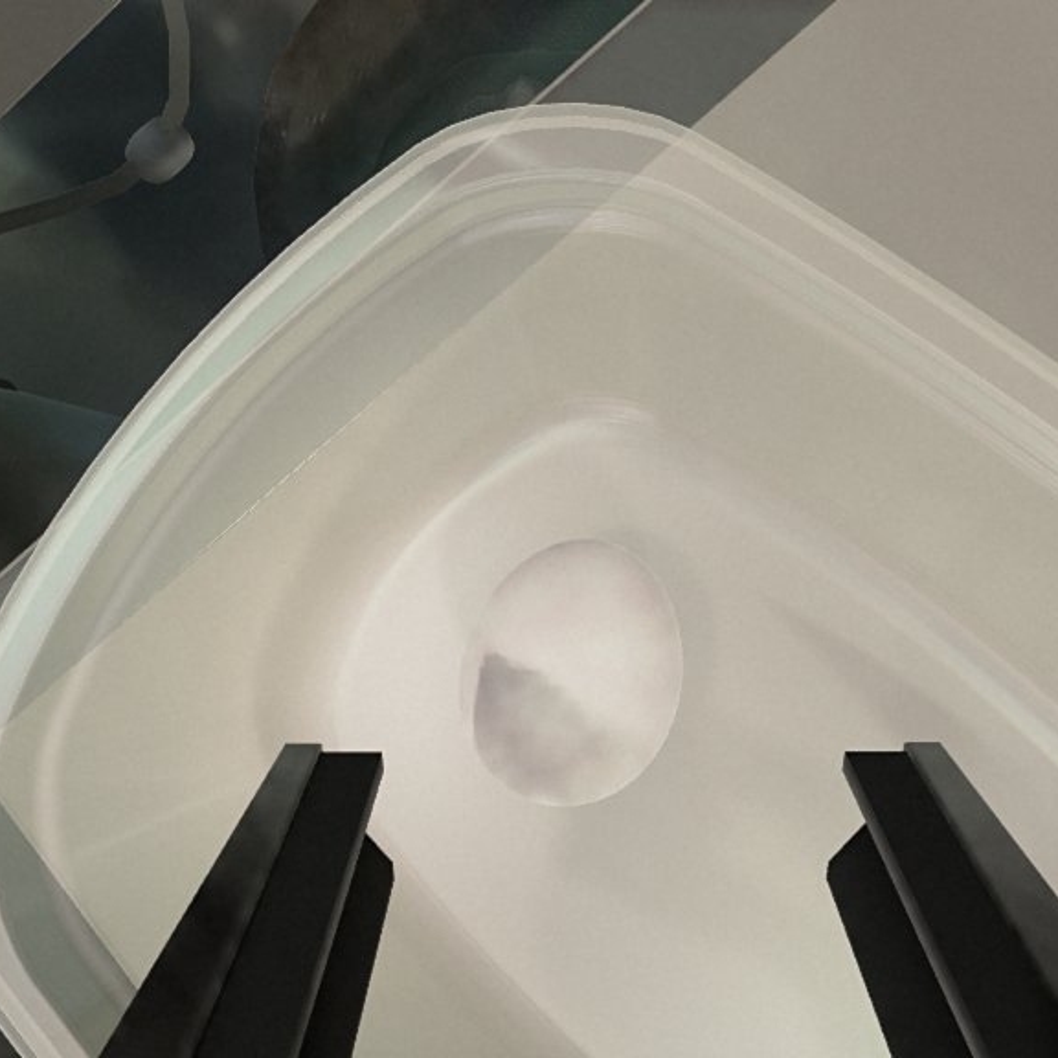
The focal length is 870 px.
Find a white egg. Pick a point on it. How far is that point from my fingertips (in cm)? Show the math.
Where the fingertips would meet: pixel (610, 792), depth ≈ 11.4 cm
White egg: pixel (583, 731), depth ≈ 14.6 cm
Ahead = object depth - fingertip depth = 14.6 - 11.4 = 3.2 cm
Right of the fingertips ≈ -0.3 cm
Down from the fingertips ≈ 0.0 cm
Total distance = √(ahead² + right² + down²) = √(3.2² + (-0.3)² + 0.0²) = 3.2 cm
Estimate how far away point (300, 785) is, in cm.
9.8
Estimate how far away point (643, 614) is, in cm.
15.4
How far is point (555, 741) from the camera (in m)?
0.15
